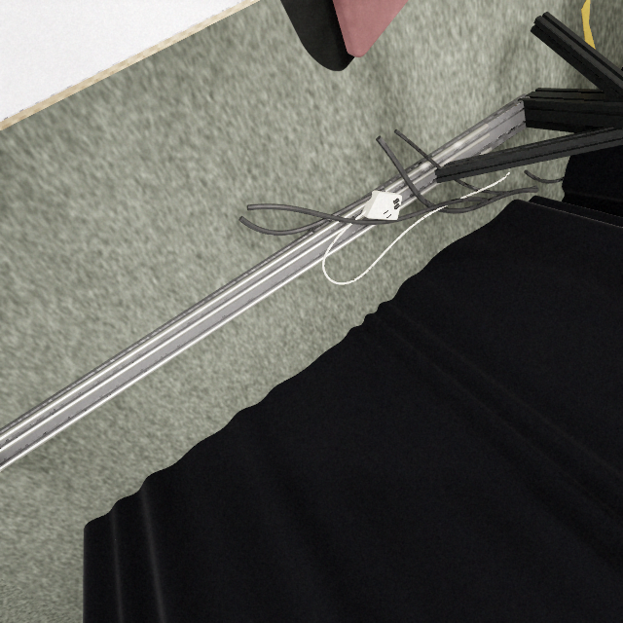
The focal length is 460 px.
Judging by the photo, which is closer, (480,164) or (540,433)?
(540,433)

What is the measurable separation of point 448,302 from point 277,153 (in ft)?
2.02

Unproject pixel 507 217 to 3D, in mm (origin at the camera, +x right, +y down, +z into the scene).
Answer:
(623, -299, 1462)

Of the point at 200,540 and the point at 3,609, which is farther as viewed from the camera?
the point at 3,609

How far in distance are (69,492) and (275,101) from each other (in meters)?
1.17

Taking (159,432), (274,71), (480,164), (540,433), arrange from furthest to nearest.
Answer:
1. (159,432)
2. (480,164)
3. (274,71)
4. (540,433)

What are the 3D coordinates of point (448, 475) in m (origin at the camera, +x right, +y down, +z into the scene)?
(0.292, 0.350, 0.981)

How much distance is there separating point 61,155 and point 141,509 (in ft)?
3.14

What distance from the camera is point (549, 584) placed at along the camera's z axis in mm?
770

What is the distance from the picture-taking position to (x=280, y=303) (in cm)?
130.0

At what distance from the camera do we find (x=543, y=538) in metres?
0.82

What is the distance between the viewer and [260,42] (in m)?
1.00

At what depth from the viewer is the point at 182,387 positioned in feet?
4.22

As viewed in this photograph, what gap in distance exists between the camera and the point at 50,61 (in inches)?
13.12

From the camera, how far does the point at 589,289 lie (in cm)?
110.9

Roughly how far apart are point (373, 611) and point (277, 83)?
111.9cm

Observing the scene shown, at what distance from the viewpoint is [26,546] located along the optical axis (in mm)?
1295

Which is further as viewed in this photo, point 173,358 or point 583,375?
point 173,358

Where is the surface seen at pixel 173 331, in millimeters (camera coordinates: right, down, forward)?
(-347, 50, 1159)

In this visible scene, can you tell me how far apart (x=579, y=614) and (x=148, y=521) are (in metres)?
1.02

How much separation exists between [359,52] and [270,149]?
41.77 inches

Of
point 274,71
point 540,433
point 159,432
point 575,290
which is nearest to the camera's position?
point 540,433

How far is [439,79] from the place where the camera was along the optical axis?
1.21 m
